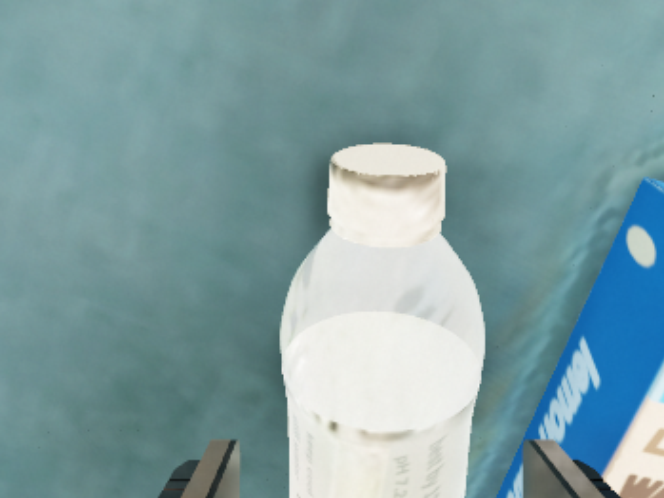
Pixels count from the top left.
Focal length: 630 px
Q: Does pixel column 101, row 268 appear deeper in the image than the clear water bottle at column 406, row 424?
A: yep
Q: Verify: pixel column 645, row 411 has smaller depth from the camera than pixel column 486, row 255.
A: yep
Q: Please tell me whether pixel column 191, row 278 or pixel column 366, row 65 is farther from the camera.
A: pixel column 191, row 278
Q: Report the depth value at pixel column 238, row 92.
A: approx. 7.2 in
Q: What is the Euclidean distance between pixel column 486, row 255 and the clear water bottle at column 406, row 424?
A: approx. 2.7 in
Q: What's the spatial distance between pixel column 185, row 8 and pixel column 645, row 411?
A: approx. 6.6 in
Q: what depth is pixel column 185, row 8 at
A: approx. 6.8 in
